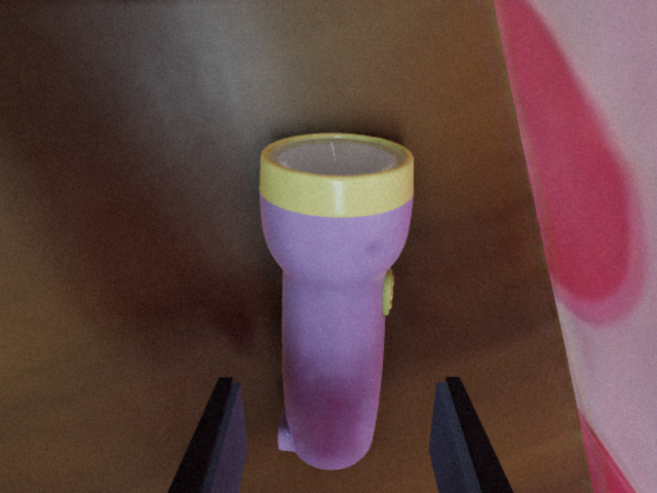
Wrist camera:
Find the distance between the surface at <108, 382> and the camera. Use cm. Return JSON.
=> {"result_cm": 18.1}
Pick the nearer of the surface at <209, 382> and the purple flashlight located at <334, 270>. Return JSON.
=> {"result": "purple flashlight located at <334, 270>"}
Quick one: depth of the surface at <157, 378>? Use cm. Return JSON.
=> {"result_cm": 18.4}
Quick one: the surface at <473, 397> nearer the lens than the surface at <180, 206>? Return JSON.
=> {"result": false}
